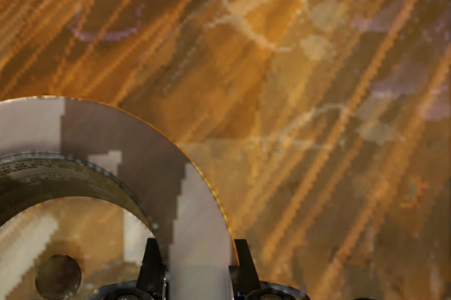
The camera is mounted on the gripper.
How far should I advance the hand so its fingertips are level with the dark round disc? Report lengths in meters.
Around 0.049 m

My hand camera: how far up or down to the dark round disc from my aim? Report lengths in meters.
Down: 0.026 m

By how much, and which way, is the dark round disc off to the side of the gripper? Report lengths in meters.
Left: 0.058 m

